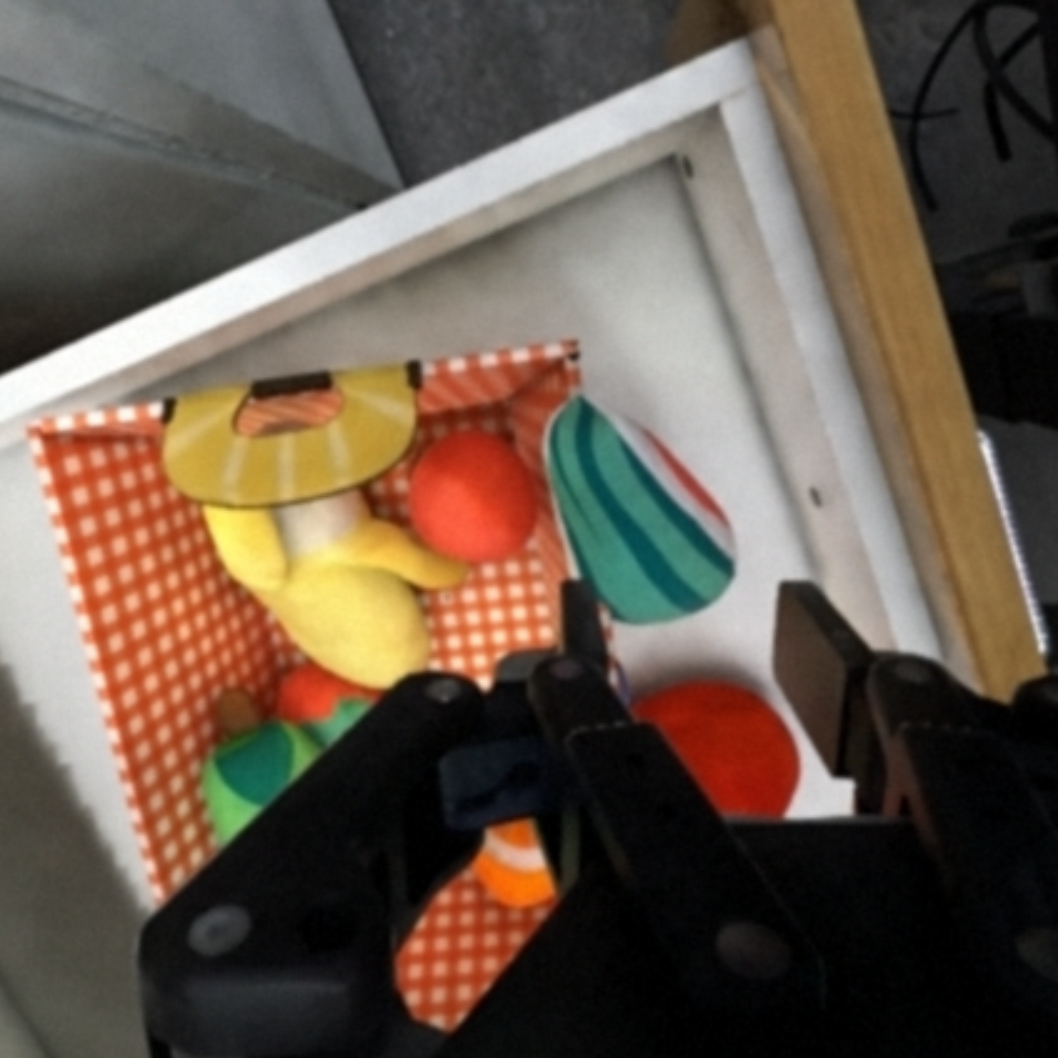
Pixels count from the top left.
* **sensor-to-red plush toy located at (x=476, y=468) distance (cm):** 30.8
* **the red plush toy located at (x=476, y=468) width (real) (cm):** 4.9
